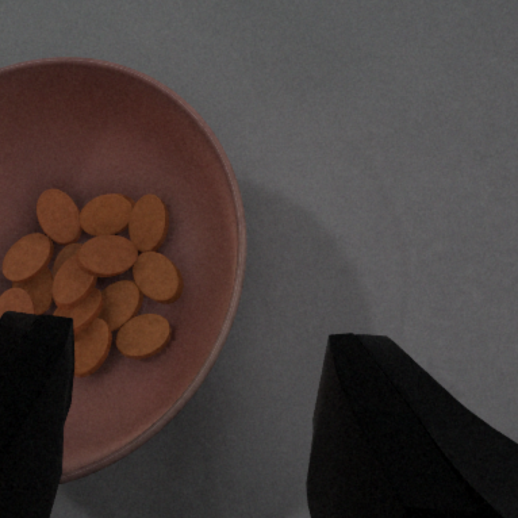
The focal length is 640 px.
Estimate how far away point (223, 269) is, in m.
0.209
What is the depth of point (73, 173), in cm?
24.4
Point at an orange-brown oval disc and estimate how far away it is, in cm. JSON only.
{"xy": [39, 286], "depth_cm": 24.0}
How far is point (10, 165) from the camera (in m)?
0.238
